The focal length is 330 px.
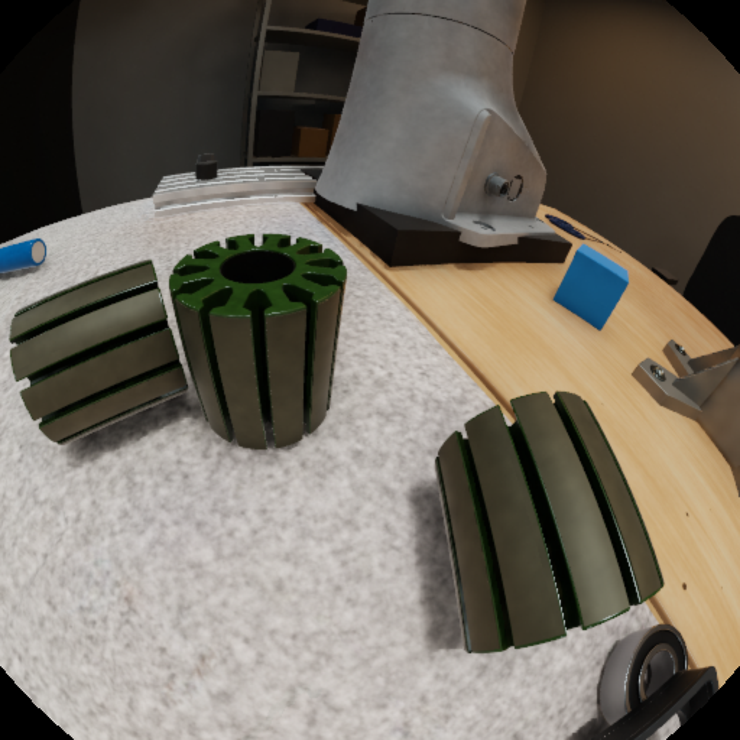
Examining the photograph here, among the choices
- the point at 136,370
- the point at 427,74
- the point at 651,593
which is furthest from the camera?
the point at 427,74

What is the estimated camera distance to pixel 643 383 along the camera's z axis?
0.143 metres

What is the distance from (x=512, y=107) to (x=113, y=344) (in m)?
0.256

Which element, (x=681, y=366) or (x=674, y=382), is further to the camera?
(x=681, y=366)

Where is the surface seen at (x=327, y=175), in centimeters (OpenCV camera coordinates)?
(-3.0, -13.8, 20.3)

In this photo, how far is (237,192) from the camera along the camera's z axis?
21.6cm

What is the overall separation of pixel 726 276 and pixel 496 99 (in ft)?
4.757

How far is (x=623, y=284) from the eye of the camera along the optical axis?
155mm

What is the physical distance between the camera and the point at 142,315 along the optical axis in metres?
0.060

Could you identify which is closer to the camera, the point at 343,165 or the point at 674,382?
the point at 674,382

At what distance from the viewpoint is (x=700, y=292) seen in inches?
31.92

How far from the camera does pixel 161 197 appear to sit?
0.601ft

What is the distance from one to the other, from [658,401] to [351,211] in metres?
0.224

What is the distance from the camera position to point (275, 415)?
0.071m

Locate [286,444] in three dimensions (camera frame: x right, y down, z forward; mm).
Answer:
(-21, 19, 81)

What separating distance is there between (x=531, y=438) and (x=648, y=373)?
161 mm

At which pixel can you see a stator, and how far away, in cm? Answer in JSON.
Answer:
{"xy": [586, 567], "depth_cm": 3.2}

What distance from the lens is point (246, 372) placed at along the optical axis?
0.060 meters
